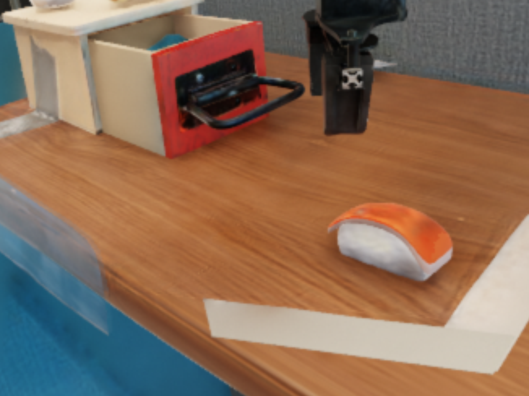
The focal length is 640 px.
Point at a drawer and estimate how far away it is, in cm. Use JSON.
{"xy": [224, 80], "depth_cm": 53.1}
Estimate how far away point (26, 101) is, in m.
0.708
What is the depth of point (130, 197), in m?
0.465
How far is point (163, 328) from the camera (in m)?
0.342
